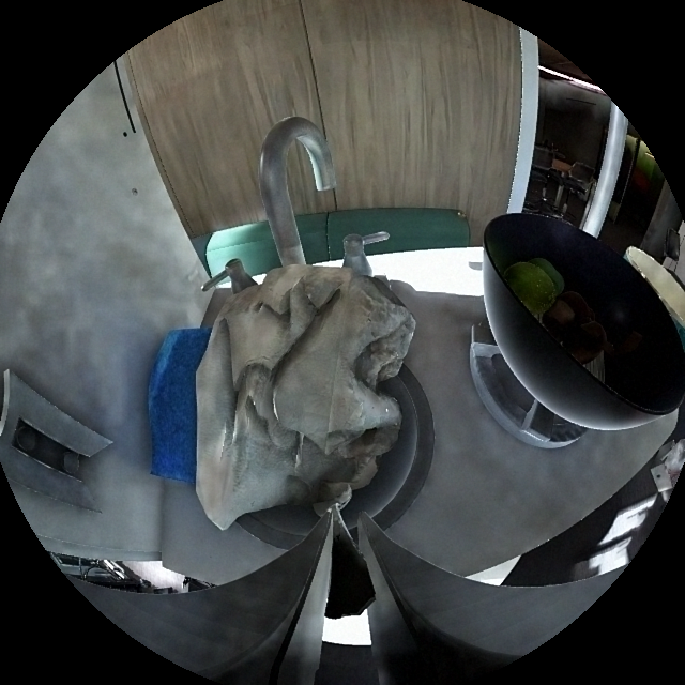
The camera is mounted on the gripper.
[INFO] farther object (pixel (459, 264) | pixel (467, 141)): Pixel (467, 141).
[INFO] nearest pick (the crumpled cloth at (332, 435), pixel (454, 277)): The crumpled cloth at (332, 435).
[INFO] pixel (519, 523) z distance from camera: 9.6 cm.
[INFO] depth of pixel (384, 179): 109.9 cm.
